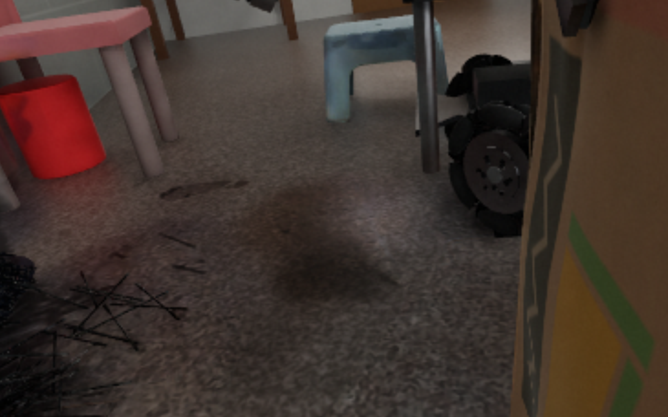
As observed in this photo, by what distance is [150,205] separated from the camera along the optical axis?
37.23 inches

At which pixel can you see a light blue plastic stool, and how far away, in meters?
(377, 41), 1.159 meters

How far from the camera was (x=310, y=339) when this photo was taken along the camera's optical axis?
0.56 metres

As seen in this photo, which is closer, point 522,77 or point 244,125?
point 522,77

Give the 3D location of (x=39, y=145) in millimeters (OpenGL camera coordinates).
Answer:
(-621, 130, -1115)

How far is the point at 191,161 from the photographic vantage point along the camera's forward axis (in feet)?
3.70

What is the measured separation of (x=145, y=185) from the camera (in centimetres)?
103.9

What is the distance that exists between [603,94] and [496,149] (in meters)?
0.50

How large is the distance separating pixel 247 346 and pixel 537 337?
398 millimetres

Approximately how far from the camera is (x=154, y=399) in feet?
1.68

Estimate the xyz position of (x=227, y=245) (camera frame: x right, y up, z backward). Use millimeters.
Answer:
(-159, -58, -770)

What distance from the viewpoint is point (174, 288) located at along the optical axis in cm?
68.8

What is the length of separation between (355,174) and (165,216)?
34.4cm

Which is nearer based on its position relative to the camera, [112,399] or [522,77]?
[112,399]

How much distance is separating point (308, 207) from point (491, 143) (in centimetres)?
33.6

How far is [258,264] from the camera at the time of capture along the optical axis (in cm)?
71.1

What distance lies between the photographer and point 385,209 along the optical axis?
2.633ft
